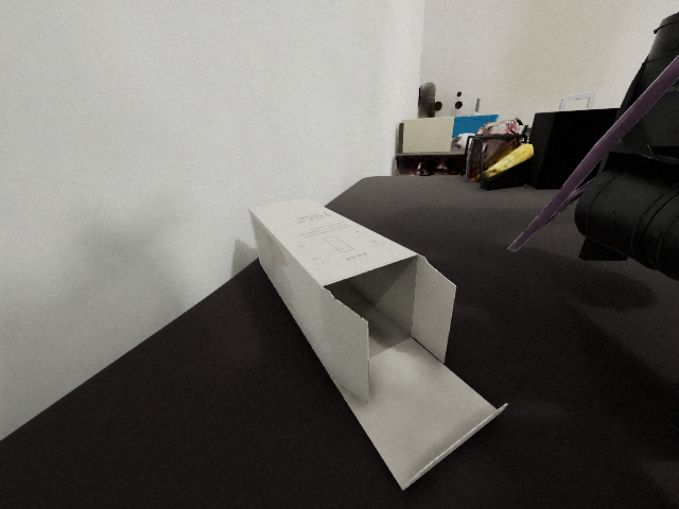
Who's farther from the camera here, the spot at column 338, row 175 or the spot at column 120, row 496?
spot at column 338, row 175
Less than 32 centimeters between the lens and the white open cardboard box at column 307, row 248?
yes
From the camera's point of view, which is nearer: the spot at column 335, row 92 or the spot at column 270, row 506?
spot at column 270, row 506
